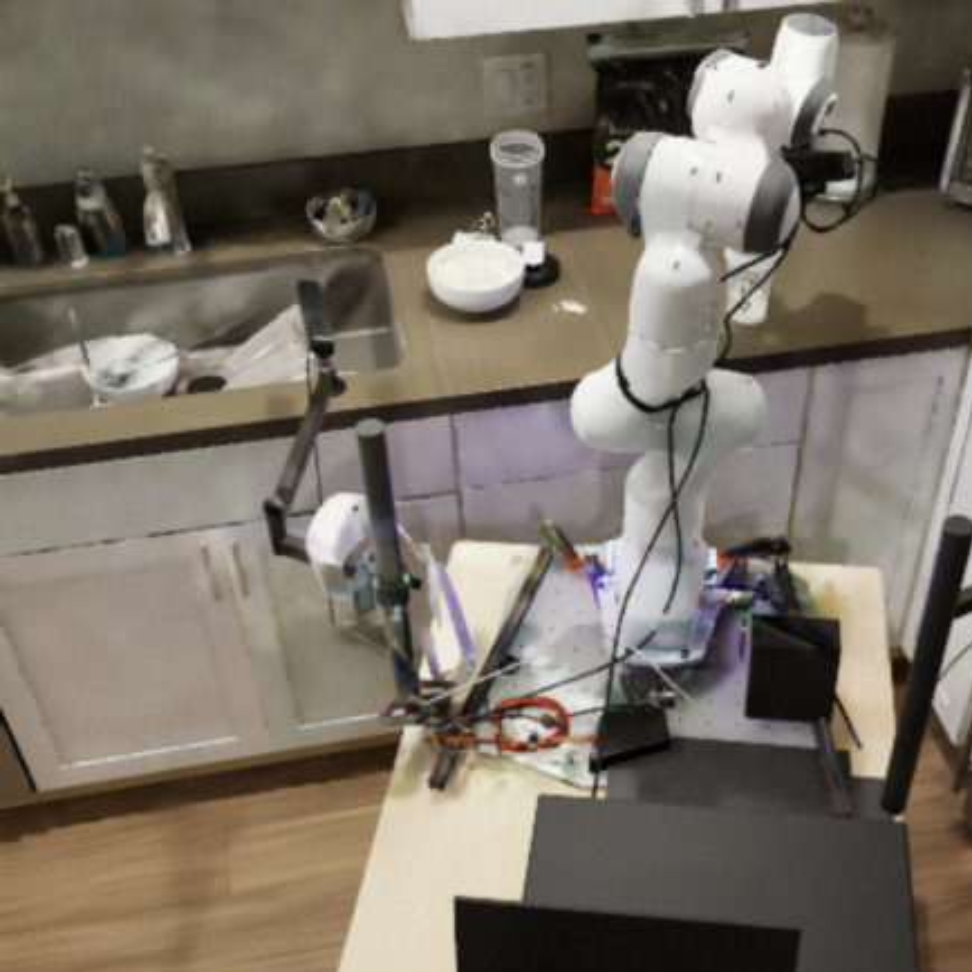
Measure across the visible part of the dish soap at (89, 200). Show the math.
Actual size ≈ 16.0 cm
Opposite edges: (79, 168), (108, 257)
Size in the image = √((108 - 79)² + (257 - 168)²) = 94 px
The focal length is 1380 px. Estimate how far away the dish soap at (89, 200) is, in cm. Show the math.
Depth = focal length · actual size / size in the image = 1380 · 16.0 / 94 = 234.9 cm
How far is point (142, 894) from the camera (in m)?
2.62
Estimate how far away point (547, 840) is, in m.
1.69
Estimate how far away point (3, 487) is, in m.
2.14
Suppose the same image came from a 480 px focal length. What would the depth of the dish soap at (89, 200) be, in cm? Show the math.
Depth = focal length · actual size / size in the image = 480 · 16.0 / 94 = 81.7 cm
